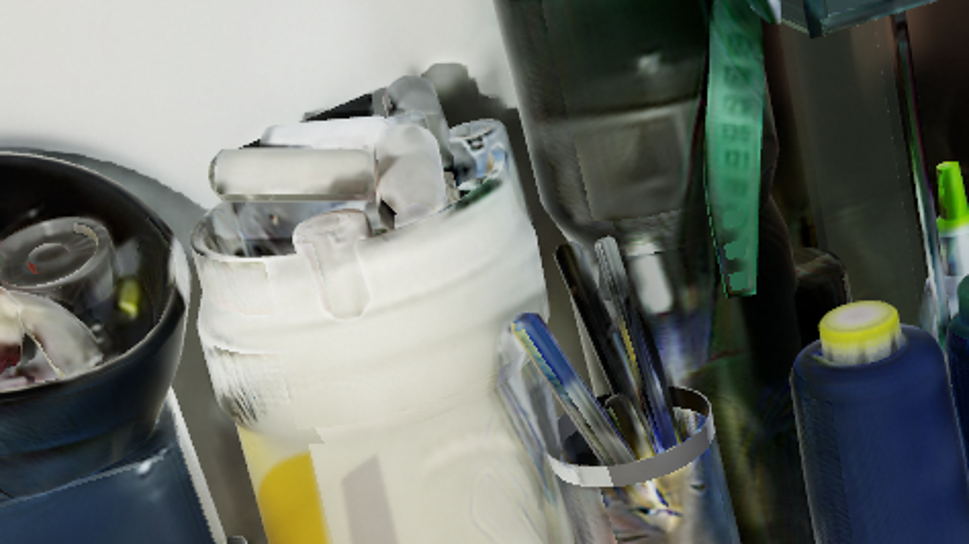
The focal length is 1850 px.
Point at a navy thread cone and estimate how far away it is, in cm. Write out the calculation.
Position in the image: (871, 426)
Edges: (805, 489), (966, 462)
Span in pixels = √((966 - 805)² + (489 - 462)²) = 163 px
Real span ≈ 5.2 cm
Depth = focal length × real span / span in pixels = 1850 × 5.2 / 163 = 59.0 cm
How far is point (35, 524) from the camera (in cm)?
59.3
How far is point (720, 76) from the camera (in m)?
0.58
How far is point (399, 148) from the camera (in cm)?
56.9
